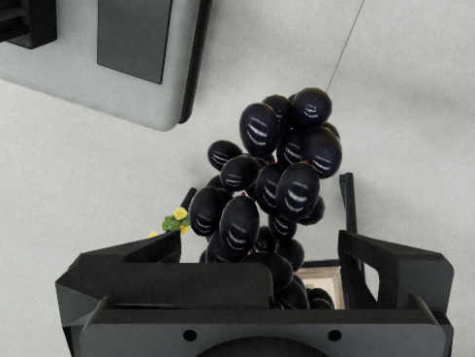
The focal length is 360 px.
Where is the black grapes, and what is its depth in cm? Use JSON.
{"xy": [279, 252], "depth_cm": 21.2}
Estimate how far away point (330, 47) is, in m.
0.893
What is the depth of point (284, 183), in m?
0.149
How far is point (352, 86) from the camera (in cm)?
93.5
